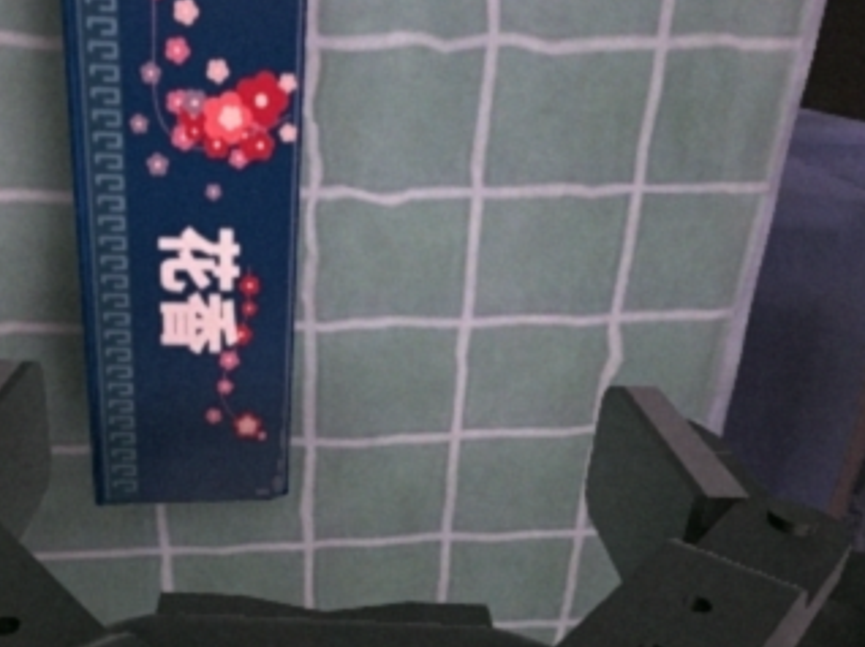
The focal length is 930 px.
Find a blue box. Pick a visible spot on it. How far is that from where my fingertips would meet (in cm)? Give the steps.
Where the fingertips would meet: pixel (320, 413), depth ≈ 15.1 cm
Blue box: pixel (197, 28), depth ≈ 20.7 cm
Forward = object depth - fingertip depth = 20.7 - 15.1 = 5.6 cm
Right of the fingertips ≈ -2.7 cm
Down from the fingertips ≈ -8.8 cm
Total distance = √(forward² + right² + down²) = √(5.6² + (-2.7)² + (-8.8)²) = 10.8 cm
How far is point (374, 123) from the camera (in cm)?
25.8
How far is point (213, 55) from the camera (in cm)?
21.0
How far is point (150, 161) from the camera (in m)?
0.219
